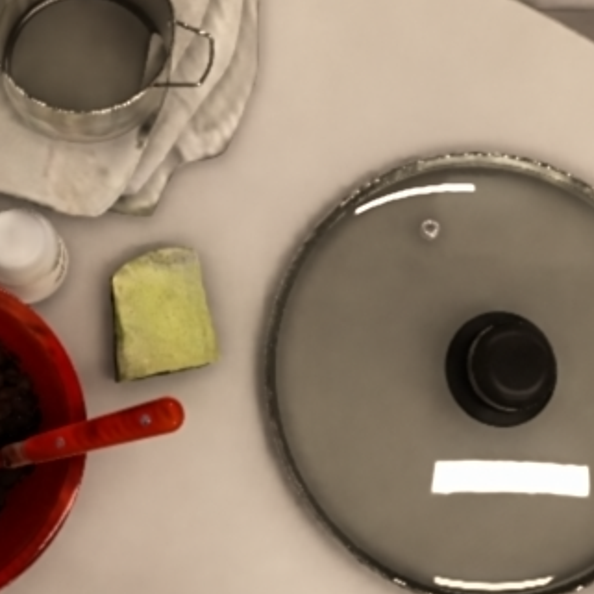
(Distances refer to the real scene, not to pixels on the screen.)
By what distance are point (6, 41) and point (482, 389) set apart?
1.030 feet

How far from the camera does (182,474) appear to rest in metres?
0.678

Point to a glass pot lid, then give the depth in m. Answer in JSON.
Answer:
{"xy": [487, 334], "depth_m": 0.652}

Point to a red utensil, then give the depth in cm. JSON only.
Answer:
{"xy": [104, 435], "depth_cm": 59.6}

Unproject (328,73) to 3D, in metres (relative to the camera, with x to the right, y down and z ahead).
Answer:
(0.018, -0.128, 0.718)

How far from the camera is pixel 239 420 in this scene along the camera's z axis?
2.248 feet

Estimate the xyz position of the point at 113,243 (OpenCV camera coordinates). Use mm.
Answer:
(-100, -29, 689)

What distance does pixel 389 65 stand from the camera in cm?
72.4

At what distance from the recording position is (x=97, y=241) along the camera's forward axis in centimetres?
68.7

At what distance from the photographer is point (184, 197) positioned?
0.697 meters

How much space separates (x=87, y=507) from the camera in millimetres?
669

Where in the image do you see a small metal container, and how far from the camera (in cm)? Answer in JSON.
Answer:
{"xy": [97, 8], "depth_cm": 69.3}

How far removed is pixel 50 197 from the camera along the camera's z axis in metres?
0.675

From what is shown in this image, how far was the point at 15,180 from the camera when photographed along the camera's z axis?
0.675m
